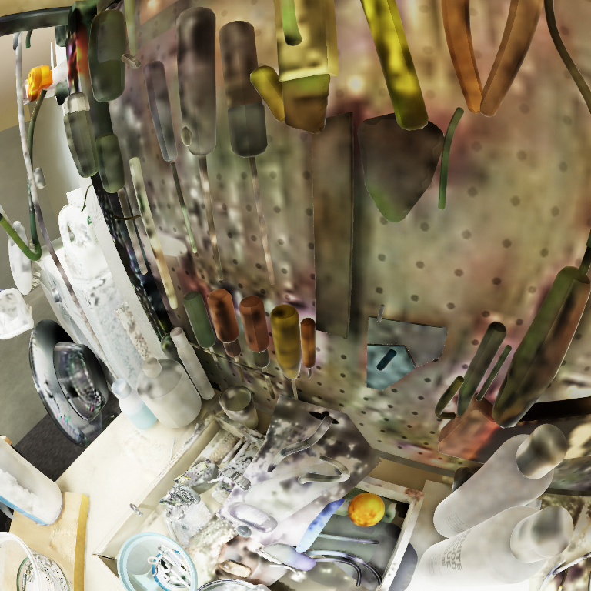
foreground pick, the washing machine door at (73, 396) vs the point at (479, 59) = the point at (479, 59)
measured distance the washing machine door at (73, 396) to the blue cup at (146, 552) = 34 in
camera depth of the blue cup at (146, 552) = 7 in
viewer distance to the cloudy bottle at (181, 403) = 13 in
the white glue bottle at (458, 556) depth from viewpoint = 4 in
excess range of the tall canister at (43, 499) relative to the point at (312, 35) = 3 in
